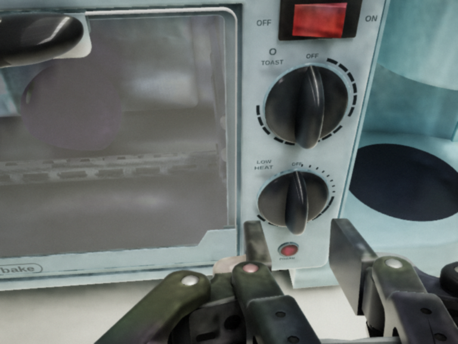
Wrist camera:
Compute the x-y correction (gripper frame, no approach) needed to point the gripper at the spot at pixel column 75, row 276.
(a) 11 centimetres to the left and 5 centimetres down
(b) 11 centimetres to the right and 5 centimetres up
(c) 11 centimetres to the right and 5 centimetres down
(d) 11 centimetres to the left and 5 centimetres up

(a)

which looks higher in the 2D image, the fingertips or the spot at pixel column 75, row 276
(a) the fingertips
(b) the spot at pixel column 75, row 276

(a)

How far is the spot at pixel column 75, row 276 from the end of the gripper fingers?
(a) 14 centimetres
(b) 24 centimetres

(a)

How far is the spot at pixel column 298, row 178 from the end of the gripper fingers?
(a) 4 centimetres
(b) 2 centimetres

(a)

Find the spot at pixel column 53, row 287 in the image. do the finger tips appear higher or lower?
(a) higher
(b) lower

(a)

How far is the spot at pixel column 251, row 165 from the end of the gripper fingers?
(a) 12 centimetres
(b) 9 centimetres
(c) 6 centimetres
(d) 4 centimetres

(d)

